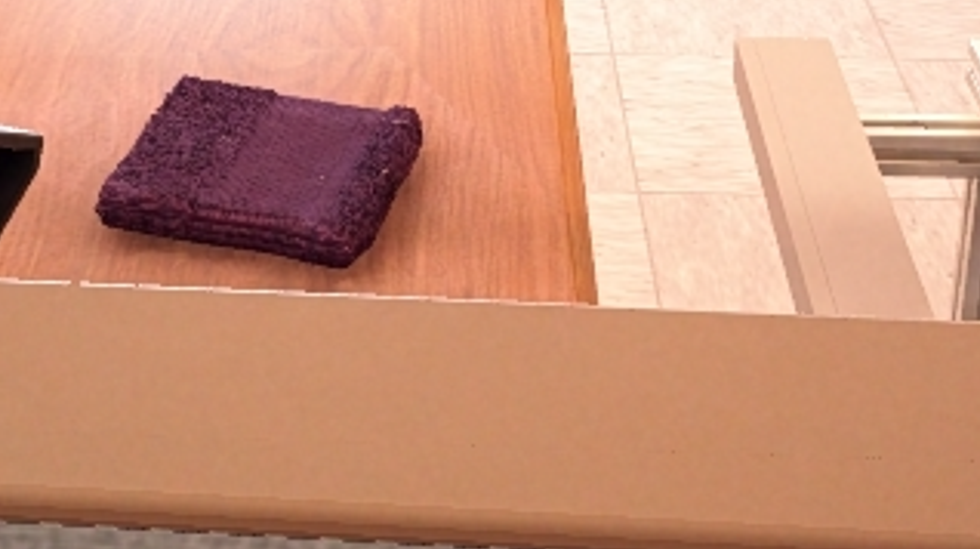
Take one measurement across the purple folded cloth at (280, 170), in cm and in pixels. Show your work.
Actual size ≈ 10.2 cm
Edge pixels: (136, 145), (393, 191)
Apparent size = √((393 − 136)² + (191 − 145)²) = 261 px
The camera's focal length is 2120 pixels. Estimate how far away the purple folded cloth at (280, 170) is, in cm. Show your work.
Depth = focal length × actual size ÷ apparent size = 2120 × 10.2 ÷ 261 = 82.9 cm
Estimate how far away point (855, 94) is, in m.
2.252
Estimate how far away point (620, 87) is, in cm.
227.4
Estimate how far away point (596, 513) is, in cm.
29.3
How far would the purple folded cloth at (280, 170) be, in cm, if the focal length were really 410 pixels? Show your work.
Depth = focal length × actual size ÷ apparent size = 410 × 10.2 ÷ 261 = 16.0 cm
